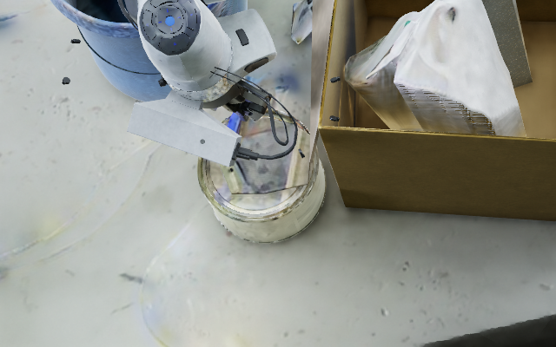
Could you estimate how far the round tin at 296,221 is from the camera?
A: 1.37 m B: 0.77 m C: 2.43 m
C: 2.43 m

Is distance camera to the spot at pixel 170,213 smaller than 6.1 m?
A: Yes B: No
A: Yes

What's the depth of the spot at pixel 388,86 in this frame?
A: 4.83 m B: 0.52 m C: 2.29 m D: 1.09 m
C: 2.29 m

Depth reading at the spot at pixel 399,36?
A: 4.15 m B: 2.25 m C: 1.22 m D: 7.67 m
B: 2.25 m

